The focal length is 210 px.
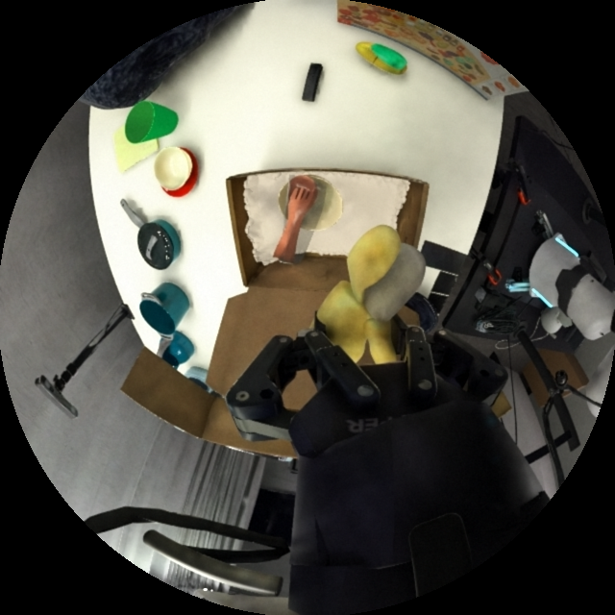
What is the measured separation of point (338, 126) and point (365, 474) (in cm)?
37.1

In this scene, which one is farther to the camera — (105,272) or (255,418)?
(105,272)

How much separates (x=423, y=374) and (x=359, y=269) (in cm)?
7.0

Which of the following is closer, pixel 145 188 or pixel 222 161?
pixel 222 161

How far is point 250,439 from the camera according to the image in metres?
0.08

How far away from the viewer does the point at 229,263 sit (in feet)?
1.34

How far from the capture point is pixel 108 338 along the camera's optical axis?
649mm

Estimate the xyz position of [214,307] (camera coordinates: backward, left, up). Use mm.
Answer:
(-488, 226, -1)

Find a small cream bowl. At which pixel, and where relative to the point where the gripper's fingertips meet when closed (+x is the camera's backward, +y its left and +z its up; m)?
(169, 166), offset (-0.103, 0.293, 0.269)

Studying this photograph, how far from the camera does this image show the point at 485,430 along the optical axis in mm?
32

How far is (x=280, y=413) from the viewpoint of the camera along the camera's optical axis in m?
0.08

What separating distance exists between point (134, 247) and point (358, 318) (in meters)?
0.57

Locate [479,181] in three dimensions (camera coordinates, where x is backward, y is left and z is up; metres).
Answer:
(-0.240, -0.302, 0.221)

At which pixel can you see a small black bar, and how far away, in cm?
(311, 73), 17.3 cm

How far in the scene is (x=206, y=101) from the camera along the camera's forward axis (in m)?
0.21

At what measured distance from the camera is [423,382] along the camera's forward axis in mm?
73

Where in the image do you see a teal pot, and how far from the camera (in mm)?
(161,315), 483 mm

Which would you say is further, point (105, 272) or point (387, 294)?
point (105, 272)

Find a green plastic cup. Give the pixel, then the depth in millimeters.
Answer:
(160, 116), 179 millimeters

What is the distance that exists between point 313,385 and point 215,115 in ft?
1.45

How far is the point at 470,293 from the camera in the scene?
428 mm
